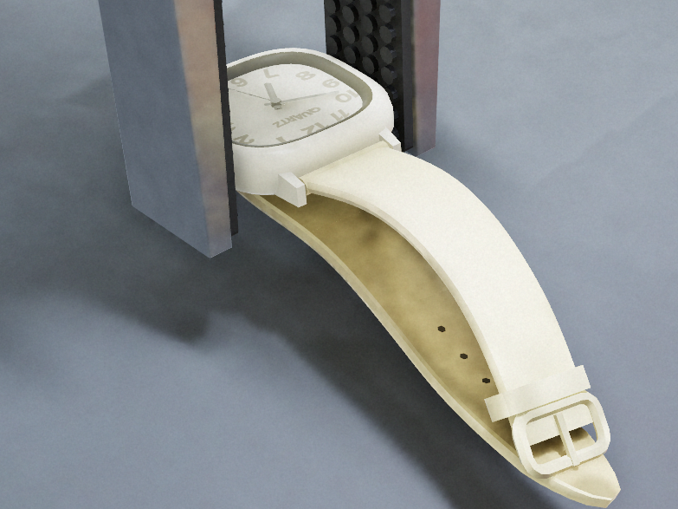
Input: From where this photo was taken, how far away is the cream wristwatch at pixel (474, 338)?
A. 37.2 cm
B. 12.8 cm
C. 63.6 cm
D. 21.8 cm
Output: A
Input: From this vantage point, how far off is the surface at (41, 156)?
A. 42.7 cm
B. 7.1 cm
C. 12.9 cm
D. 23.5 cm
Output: A
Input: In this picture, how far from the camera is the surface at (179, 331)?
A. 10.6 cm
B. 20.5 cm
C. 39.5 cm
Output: C
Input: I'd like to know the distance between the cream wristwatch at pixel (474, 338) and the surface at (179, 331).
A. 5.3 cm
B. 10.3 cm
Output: A
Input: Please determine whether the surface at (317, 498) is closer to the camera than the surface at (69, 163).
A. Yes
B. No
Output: A
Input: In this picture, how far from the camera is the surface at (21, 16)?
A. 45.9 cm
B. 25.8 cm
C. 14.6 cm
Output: A
